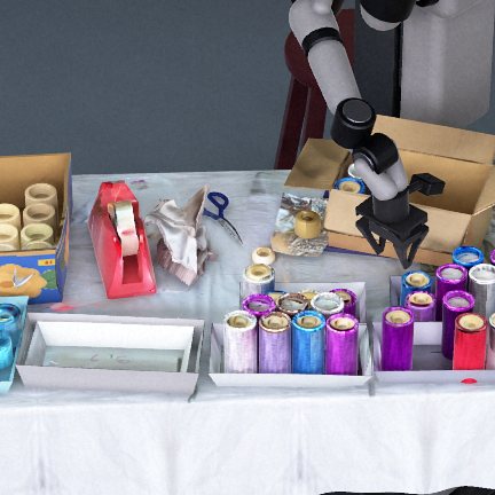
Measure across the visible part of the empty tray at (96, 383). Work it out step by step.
Actual size ~ 29.0 cm
Opposite edges: (19, 349), (200, 356)
Size in the image = sqrt((200 - 19)**2 + (356 - 349)**2) = 181 px
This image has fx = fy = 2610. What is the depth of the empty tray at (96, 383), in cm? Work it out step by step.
Distance from the camera = focal length * actual size / size in the image = 2610 * 29.0 / 181 = 418.2 cm
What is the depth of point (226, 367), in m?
4.190
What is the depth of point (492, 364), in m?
4.207
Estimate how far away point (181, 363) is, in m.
4.224
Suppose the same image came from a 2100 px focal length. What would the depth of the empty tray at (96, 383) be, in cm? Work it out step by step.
Distance from the camera = focal length * actual size / size in the image = 2100 * 29.0 / 181 = 336.5 cm
